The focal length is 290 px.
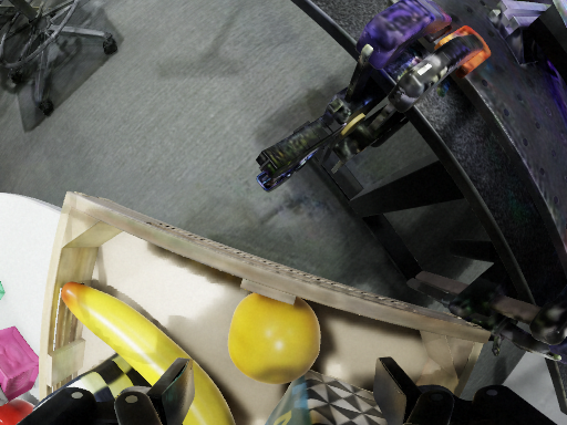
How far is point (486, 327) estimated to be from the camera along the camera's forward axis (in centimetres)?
20.4

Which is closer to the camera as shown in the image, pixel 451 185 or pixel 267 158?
pixel 267 158

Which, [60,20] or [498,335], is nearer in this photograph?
[498,335]

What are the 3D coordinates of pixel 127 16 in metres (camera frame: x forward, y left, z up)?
(1.017, 0.725, 0.916)

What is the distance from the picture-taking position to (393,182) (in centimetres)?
48.3

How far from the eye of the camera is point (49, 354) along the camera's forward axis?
0.497ft

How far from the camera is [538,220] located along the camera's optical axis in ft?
0.534

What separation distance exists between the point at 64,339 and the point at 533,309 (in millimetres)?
359

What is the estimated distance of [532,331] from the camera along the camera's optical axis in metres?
0.133

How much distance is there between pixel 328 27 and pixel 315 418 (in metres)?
0.250

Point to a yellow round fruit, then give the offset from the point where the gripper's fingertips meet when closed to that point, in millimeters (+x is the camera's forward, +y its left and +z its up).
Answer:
(284, 341), offset (24, 0, 4)

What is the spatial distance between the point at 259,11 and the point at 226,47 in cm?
22.5

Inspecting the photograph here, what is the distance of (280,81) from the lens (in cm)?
98.4

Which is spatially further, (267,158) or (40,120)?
(40,120)

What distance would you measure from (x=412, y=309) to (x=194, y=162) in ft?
2.985

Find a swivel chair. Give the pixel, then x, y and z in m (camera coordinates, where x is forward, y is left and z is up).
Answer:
(45,35), at (0.842, 1.074, 0.798)

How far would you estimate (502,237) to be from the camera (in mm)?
163

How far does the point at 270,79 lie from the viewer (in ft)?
3.229

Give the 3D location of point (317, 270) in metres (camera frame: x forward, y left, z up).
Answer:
(0.934, -0.109, -0.188)
